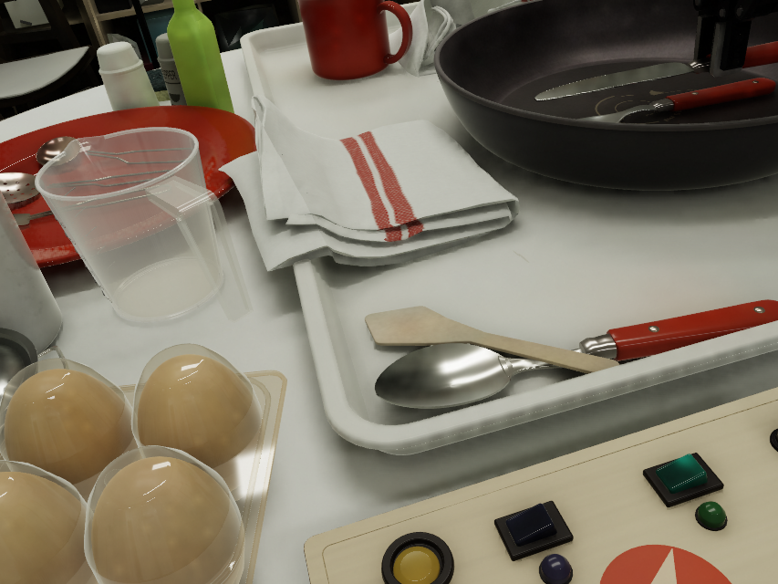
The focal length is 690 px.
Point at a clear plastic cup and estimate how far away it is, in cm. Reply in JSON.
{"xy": [136, 260], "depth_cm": 35.1}
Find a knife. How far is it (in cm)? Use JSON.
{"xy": [646, 73], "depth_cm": 47.4}
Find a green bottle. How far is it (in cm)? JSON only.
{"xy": [192, 34], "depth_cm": 56.6}
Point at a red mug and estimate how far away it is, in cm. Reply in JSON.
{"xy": [333, 36], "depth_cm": 63.9}
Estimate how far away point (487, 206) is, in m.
0.411
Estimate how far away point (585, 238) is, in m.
0.397
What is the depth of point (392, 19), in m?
0.796
